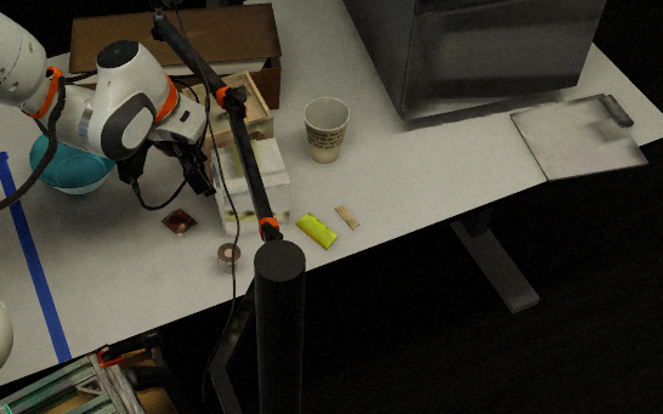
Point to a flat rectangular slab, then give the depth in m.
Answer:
(578, 136), 1.902 m

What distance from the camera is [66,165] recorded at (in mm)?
1802

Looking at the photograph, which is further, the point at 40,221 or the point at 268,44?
the point at 268,44

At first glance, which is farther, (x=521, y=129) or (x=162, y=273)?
(x=521, y=129)

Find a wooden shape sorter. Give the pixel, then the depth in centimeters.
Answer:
(262, 128), 173.1 centimeters

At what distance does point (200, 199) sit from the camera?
1.77 meters

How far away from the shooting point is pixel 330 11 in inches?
83.81

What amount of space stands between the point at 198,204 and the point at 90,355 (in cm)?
41.7

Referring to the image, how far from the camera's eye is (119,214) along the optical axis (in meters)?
1.74

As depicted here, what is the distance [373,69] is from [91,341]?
0.87 meters

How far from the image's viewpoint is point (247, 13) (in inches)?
75.50

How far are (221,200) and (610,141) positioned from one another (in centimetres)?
81.8

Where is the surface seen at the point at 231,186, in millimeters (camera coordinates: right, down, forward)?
(-181, -37, 1623)

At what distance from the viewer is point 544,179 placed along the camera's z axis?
6.033ft

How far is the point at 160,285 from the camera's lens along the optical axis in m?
1.64

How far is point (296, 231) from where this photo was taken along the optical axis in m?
1.73

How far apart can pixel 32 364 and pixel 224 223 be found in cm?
43.1

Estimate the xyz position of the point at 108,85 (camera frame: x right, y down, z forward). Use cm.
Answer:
(-33.5, -18.3, 134.1)

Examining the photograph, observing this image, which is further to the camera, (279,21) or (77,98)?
(279,21)

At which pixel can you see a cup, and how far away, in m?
(322, 112), 1.817 m
